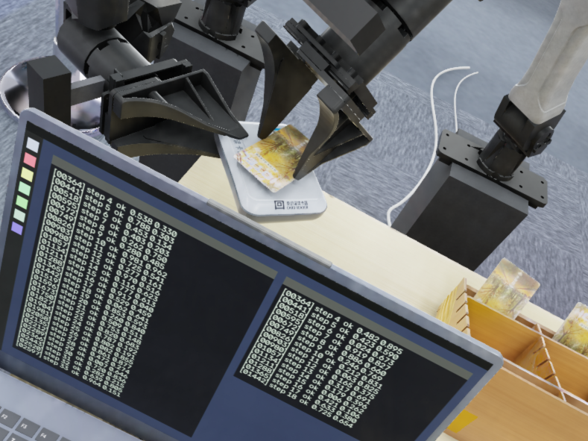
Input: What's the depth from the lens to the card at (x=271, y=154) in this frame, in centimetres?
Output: about 53.4cm
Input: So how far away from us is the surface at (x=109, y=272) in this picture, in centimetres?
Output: about 40.6cm
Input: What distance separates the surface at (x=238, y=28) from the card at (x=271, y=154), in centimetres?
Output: about 43.9cm
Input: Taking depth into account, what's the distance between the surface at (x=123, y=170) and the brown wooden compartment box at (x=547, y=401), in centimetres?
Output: about 41.2cm
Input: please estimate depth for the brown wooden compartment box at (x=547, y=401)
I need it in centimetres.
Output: about 48.9cm
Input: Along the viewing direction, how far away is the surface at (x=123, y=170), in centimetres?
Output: about 36.4cm
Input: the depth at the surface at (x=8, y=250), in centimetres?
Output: about 42.0cm
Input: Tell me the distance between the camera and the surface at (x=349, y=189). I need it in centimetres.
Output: about 189.8cm
